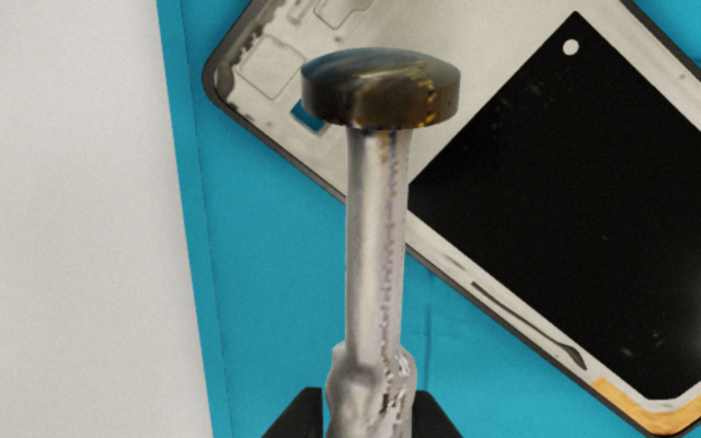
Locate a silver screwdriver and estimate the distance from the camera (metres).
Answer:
(413, 85), 0.074 metres

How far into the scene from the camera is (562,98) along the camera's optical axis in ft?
0.477

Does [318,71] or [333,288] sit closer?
[318,71]

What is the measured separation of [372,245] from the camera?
0.287 ft

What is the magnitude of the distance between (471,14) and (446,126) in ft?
0.079

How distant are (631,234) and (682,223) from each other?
12 mm

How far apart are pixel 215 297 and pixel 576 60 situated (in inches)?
4.02

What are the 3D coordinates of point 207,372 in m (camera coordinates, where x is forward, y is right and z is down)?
(0.184, -0.039, 0.042)

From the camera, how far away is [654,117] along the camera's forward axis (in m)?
0.146

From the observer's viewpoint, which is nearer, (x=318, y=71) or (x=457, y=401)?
(x=318, y=71)

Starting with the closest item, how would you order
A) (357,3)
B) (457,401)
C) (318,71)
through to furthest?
(318,71), (357,3), (457,401)

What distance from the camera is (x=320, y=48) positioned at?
14.3 centimetres

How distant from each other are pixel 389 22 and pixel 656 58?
0.184ft

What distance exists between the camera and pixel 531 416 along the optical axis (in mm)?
189

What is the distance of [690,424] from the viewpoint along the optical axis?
18.2cm

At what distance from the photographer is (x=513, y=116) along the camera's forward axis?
5.80 inches

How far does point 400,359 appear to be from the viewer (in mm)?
99

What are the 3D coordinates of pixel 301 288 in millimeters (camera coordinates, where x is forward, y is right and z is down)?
(173, -12, 18)
